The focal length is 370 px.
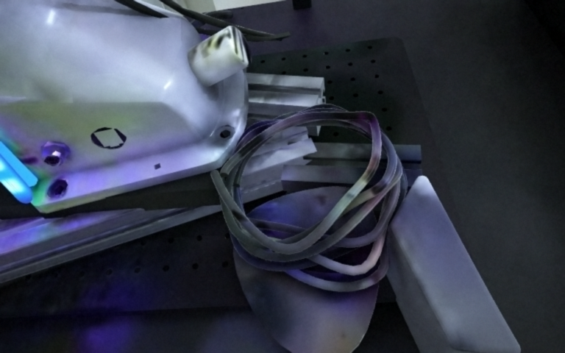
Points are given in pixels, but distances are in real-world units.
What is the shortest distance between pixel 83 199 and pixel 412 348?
262mm

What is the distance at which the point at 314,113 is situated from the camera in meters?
0.260

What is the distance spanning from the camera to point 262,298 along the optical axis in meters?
0.233

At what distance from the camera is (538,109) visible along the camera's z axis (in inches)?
14.10

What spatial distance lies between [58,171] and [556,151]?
42.0 cm

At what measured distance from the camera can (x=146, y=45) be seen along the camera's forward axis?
0.254m

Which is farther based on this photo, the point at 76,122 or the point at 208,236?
the point at 208,236

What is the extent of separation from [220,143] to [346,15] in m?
0.315

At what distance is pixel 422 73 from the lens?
1.348ft

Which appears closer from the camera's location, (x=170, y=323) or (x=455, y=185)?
(x=170, y=323)

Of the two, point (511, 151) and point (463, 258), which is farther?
point (511, 151)

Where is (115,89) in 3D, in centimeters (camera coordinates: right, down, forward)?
(-10.8, -5.6, 23.8)

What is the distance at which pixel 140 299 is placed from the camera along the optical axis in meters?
0.295

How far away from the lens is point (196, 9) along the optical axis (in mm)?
1341

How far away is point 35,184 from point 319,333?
23.9 centimetres

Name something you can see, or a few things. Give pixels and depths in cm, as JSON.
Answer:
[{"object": "coil", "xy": [229, 173], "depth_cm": 25.1}]

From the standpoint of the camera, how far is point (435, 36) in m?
0.443

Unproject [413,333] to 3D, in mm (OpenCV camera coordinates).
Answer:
(89, 107, 252)
